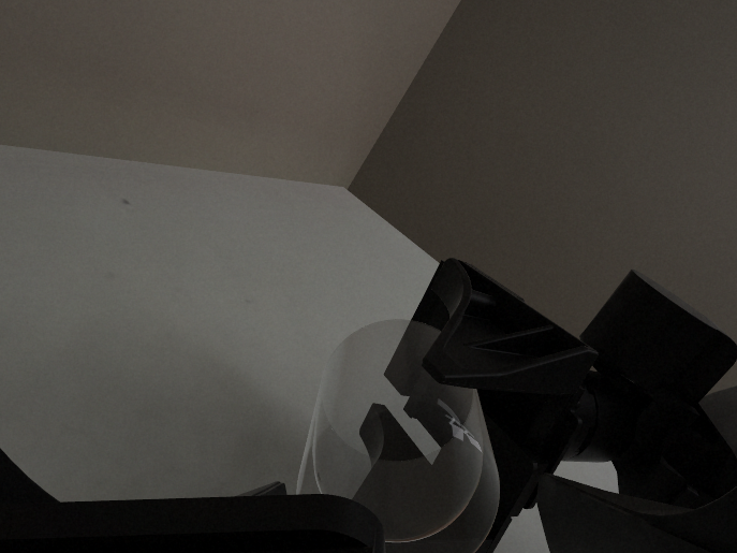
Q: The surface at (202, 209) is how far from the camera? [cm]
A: 60.5 centimeters.
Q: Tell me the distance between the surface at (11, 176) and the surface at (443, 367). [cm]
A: 44.6 centimeters.
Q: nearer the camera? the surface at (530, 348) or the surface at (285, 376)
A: The surface at (530, 348).
